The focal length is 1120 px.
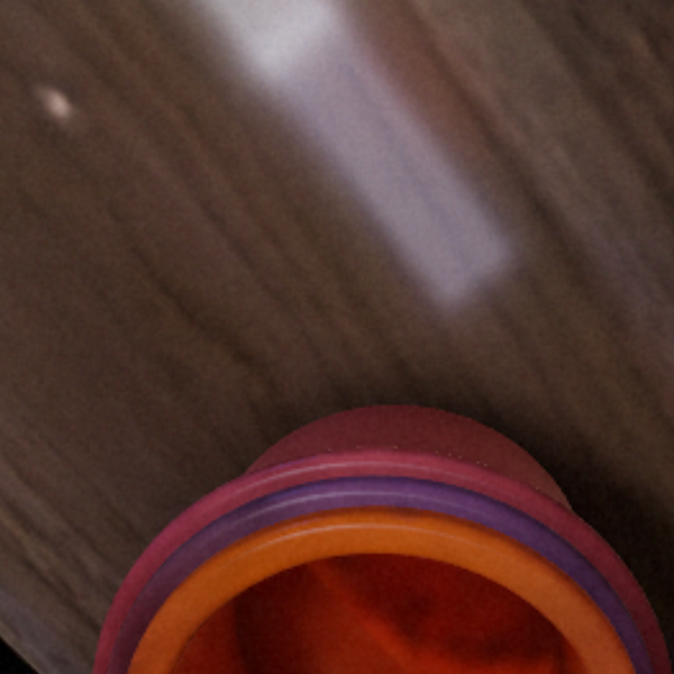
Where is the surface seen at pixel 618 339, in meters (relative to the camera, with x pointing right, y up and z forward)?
(0.040, 0.000, 0.156)

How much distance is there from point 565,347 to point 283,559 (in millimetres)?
60

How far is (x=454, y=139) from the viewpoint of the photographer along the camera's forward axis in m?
0.153

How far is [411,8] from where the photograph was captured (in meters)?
0.150

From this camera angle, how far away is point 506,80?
5.92 inches

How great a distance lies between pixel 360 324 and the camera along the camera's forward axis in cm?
16.0

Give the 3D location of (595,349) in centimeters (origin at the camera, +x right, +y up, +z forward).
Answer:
(3.7, -0.2, 15.7)

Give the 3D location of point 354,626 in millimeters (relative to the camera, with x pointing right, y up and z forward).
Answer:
(2, -41, 153)

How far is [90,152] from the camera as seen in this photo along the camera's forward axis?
15.8 centimetres

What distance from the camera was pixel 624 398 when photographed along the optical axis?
6.23 inches

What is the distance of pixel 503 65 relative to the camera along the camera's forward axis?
15.0cm

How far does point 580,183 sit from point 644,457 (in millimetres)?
40

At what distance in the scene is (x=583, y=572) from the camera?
0.383 ft

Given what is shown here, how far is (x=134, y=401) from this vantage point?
166 millimetres

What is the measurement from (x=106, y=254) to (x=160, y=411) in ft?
0.076
